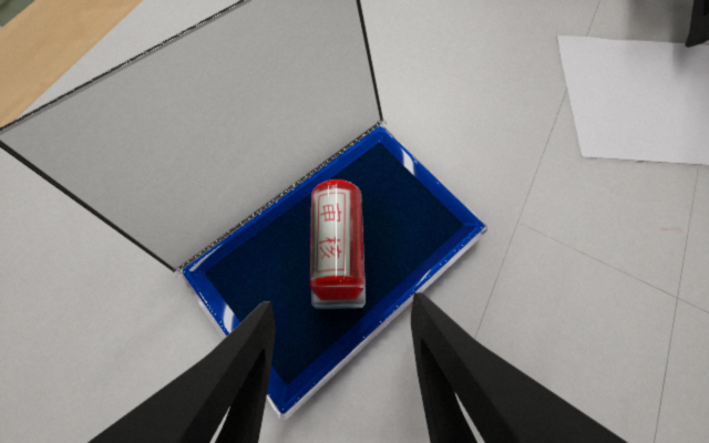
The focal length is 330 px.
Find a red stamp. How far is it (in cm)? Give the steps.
Location: (337, 196)
Edges: (310, 244), (363, 244)
Span in the image = 363 - 310 = 53 px
True span: about 1.9 cm
Distance from the camera = focal length * true span / span in the image = 330 * 1.9 / 53 = 11.8 cm
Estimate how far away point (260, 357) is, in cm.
10.1
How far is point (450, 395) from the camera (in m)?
0.093
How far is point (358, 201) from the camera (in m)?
0.123
